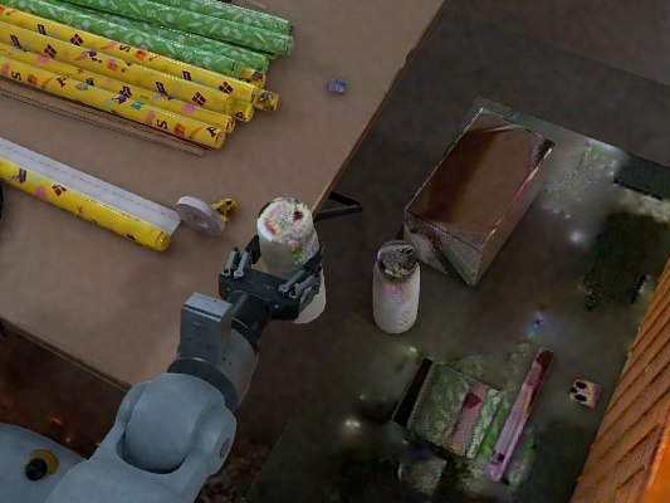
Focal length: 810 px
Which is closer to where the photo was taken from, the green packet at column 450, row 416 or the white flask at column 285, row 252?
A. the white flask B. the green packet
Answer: A
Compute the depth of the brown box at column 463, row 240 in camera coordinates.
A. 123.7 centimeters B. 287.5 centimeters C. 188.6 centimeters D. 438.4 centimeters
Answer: A
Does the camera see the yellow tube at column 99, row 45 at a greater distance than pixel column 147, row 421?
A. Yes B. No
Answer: A
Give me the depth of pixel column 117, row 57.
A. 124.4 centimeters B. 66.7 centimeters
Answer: A
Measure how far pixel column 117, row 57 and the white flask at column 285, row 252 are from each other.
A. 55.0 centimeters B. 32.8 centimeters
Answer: A
